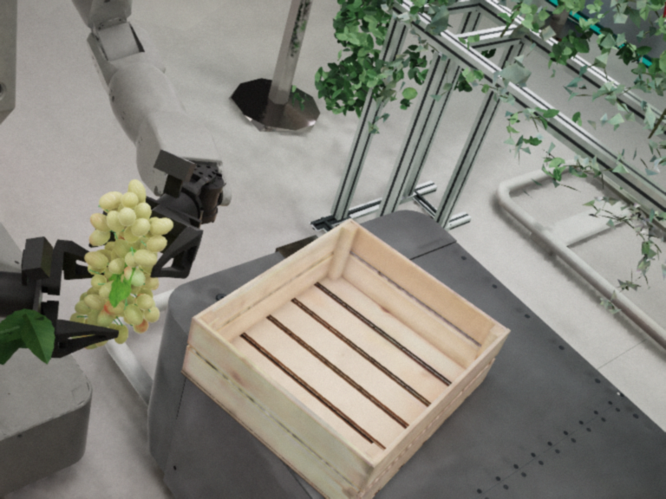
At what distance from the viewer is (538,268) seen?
2.740 metres

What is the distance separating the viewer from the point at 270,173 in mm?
2756

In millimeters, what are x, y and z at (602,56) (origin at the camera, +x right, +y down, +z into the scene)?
(561, -402, 1794)

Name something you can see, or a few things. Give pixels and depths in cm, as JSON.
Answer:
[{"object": "wooden basket", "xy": [282, 372], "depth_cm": 151.6}]

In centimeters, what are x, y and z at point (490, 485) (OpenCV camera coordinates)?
(26.6, 40.0, 145.6)

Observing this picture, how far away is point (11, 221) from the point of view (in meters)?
2.303

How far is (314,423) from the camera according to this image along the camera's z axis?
1.292 metres

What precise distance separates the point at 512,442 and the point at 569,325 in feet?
3.621

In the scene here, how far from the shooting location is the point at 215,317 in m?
1.392

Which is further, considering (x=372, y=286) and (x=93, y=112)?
(x=93, y=112)

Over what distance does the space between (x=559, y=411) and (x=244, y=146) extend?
1.543 metres

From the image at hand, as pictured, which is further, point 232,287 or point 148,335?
point 148,335

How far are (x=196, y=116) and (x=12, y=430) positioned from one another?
154.2 centimetres

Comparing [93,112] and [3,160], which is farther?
[93,112]

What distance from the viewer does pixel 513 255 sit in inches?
108.58

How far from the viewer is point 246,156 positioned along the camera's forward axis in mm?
2794

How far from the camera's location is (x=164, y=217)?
105.9 centimetres
